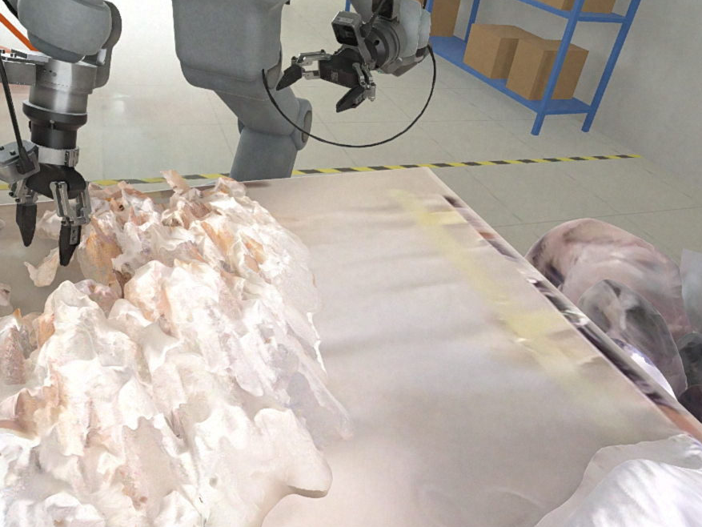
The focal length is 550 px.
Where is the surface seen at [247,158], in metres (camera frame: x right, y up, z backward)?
(-0.302, 0.308, -1.609)

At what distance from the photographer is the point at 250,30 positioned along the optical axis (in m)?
1.125

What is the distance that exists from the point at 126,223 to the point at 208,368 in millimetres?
247

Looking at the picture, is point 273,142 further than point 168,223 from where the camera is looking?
Yes

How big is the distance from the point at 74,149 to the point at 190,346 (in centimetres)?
30.2

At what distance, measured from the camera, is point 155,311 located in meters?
0.609

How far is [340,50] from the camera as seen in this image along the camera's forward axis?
0.865 m

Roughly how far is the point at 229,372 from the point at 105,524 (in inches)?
7.25

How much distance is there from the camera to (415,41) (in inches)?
37.13

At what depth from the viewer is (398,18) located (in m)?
0.903

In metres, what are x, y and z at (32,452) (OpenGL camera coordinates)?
(-0.268, -0.160, -0.460)

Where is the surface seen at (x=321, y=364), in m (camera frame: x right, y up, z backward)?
(-0.037, -0.126, -0.679)

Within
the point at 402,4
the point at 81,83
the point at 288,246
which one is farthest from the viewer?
the point at 402,4

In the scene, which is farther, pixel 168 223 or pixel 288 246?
pixel 288 246

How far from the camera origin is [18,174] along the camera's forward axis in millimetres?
635

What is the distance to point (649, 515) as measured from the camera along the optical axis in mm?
465

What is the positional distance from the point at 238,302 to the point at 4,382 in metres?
0.239

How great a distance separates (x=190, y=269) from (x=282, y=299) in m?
0.135

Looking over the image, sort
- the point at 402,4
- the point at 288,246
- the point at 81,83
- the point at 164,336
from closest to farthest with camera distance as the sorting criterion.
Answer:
1. the point at 164,336
2. the point at 81,83
3. the point at 288,246
4. the point at 402,4

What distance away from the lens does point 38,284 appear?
0.715 m

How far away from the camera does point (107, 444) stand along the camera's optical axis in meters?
0.494

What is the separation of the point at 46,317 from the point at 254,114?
1003mm

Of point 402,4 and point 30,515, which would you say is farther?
point 402,4
